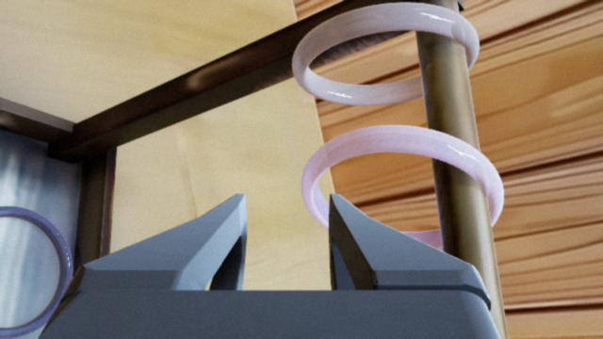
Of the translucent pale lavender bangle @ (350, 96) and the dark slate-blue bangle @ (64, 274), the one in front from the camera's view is the translucent pale lavender bangle.
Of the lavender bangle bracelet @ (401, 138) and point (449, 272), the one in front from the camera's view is point (449, 272).
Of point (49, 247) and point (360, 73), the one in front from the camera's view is point (49, 247).
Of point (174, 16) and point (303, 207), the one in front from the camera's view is point (174, 16).
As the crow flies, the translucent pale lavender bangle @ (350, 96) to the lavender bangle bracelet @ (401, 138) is 73 mm.
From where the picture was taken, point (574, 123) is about 478 mm away.
